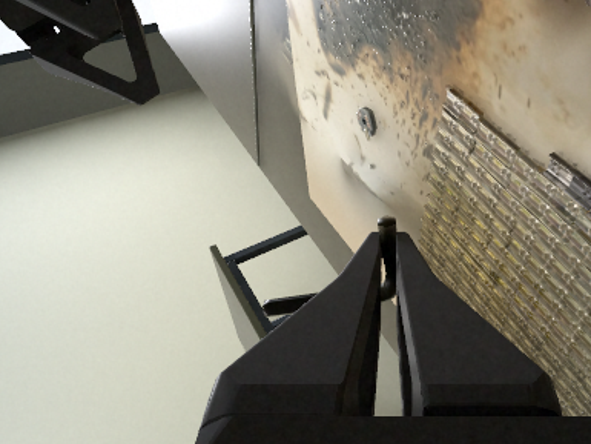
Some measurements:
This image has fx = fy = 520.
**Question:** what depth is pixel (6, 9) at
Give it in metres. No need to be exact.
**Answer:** Approximately 0.32 m.

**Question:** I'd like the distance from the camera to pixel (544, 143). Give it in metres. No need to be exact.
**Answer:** Approximately 0.24 m.

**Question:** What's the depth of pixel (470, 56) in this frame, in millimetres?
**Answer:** Approximately 265 mm.

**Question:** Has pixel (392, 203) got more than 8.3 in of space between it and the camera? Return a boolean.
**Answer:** True

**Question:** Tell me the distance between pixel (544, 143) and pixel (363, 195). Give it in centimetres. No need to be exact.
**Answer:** Approximately 25 cm.

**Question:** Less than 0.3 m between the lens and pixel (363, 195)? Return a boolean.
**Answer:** False

